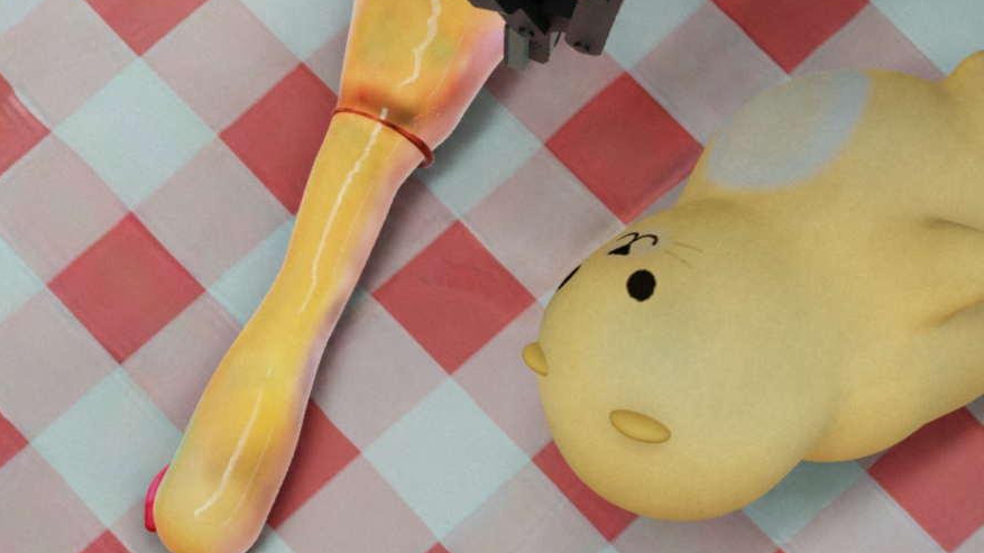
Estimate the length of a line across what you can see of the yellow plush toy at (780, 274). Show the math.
Actual span ≈ 11.7 cm
Opposite edges: (720, 127), (855, 458)
Span in pixels = √((855 − 720)² + (458 − 127)²) = 357 px
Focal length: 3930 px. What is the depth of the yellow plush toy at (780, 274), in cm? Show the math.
Depth = focal length × actual span / span in pixels = 3930 × 11.7 / 357 = 128.8 cm
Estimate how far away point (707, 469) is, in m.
1.206
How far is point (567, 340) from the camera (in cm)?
121.6
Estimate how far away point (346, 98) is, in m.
1.333
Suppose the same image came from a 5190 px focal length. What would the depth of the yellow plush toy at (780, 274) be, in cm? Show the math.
Depth = focal length × actual span / span in pixels = 5190 × 11.7 / 357 = 170.1 cm
